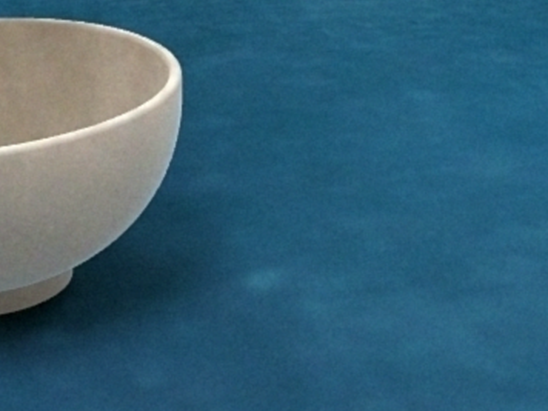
The white bowl near 43,122 is at a depth of 21.4 inches.
Point 530,396 lies at roughly 17.3 inches from the camera.
From where the picture was taken, point 399,222 is about 21.4 inches away.
Measured from the camera, point 457,77 is 26.2 inches away.
The distance separating point 457,77 and the white bowl near 43,122 is roughly 7.2 inches.
The vector from point 491,94 to point 53,390 has a length of 9.9 inches.
Comparing point 162,327 with point 430,174, the object at greater depth is point 430,174.
